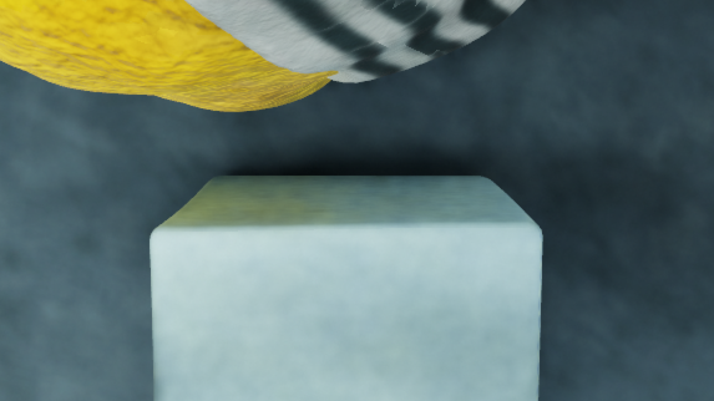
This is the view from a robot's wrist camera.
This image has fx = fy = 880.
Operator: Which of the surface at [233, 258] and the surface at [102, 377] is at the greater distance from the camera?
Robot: surface at [102, 377]
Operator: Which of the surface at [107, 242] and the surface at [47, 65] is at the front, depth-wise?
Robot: surface at [47, 65]
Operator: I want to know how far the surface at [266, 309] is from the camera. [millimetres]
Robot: 155
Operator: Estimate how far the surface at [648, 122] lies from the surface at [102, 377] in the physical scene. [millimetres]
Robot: 155
